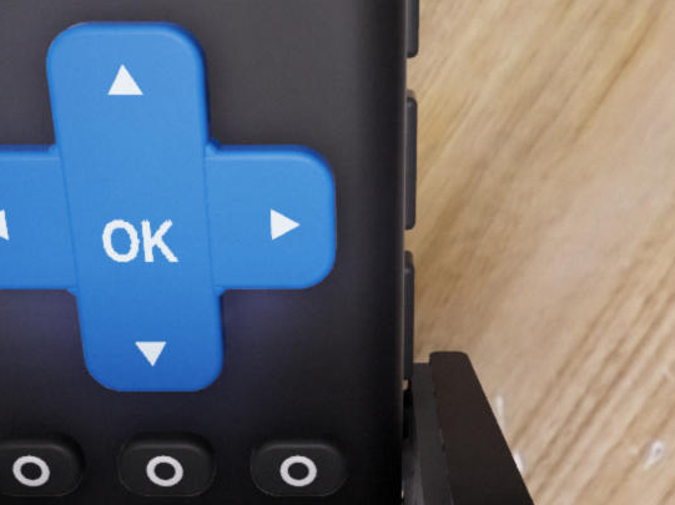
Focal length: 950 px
Q1. I need the depth offset of pixel (602, 152) relative to pixel (353, 269), please. (Unit: mm) Answer in a sentence.
A1. My estimate is 140 mm.

Q2. Depth order question: does pixel (348, 171) come after pixel (479, 149) going away from the camera? (yes/no)
A2. no

Q3. Find the depth of pixel (519, 87). (Unit: mm) Tell me briefly.
A3. Somewhere near 209 mm.

Q4. Does pixel (66, 259) lie beyond 130 mm of the camera? (yes/no)
A4. no

Q5. Measure the straight-line distance from pixel (353, 269) to pixel (519, 87). (Unit: mm) Answer in a sentence.
A5. The distance is about 145 mm.

